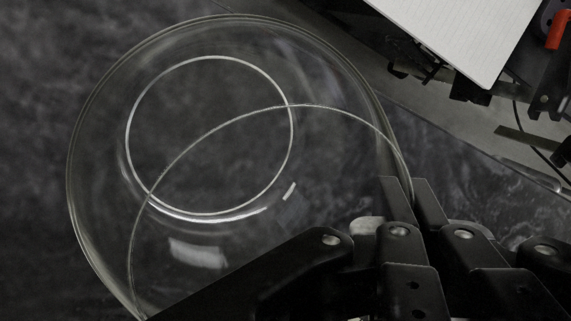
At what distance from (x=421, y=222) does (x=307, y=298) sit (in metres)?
0.041

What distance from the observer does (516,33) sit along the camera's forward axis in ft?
1.535

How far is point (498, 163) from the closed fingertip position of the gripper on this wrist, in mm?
211

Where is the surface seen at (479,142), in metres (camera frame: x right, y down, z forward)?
(0.611, -0.055, 1.536)

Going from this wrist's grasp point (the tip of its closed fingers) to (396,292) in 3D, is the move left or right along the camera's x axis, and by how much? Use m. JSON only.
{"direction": "left", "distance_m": 0.018}

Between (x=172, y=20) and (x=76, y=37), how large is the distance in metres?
0.044

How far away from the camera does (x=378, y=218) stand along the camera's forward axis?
0.471ft

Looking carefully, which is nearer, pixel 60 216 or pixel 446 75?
pixel 60 216

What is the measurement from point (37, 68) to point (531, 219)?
0.358m

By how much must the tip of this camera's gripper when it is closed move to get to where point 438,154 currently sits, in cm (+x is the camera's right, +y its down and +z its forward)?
(6.2, -1.9, 15.3)

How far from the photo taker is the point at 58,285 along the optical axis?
0.253 meters

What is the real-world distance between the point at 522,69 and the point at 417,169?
0.827ft

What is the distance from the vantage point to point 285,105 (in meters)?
0.125

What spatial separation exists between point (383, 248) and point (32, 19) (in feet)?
0.597

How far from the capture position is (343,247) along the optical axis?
0.118m

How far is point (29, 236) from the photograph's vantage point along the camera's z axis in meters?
0.239

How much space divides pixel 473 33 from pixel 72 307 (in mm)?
395

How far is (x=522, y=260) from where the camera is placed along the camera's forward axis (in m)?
0.119

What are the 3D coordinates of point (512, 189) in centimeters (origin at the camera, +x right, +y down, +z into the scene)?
(16.9, 2.2, 36.5)

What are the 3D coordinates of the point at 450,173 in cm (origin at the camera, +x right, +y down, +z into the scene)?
(11.3, 0.9, 33.5)

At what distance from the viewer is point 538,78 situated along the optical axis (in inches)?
20.07

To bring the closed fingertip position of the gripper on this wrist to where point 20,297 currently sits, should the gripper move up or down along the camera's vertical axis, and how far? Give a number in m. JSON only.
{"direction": "down", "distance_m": 0.054}

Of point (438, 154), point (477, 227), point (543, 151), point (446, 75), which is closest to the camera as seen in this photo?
point (477, 227)

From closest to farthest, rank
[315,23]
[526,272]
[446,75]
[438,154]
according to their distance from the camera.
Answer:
1. [526,272]
2. [438,154]
3. [446,75]
4. [315,23]

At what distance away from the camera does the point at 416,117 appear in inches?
12.15

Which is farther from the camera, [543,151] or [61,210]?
[543,151]

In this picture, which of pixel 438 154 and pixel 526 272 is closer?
pixel 526 272
